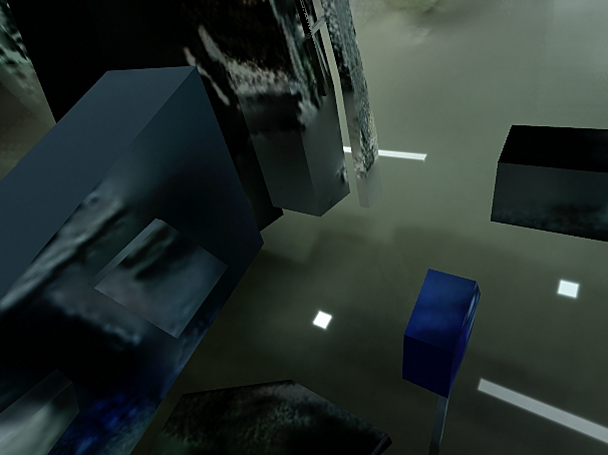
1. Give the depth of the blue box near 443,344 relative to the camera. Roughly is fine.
about 44 centimeters
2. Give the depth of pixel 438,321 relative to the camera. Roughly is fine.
about 46 centimeters
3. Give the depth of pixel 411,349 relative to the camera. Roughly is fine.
about 47 centimeters
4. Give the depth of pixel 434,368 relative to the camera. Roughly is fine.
about 46 centimeters
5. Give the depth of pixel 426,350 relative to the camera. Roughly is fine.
about 46 centimeters
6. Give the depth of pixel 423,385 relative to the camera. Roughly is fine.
about 48 centimeters
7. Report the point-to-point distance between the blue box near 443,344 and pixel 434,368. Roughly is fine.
about 4 centimeters
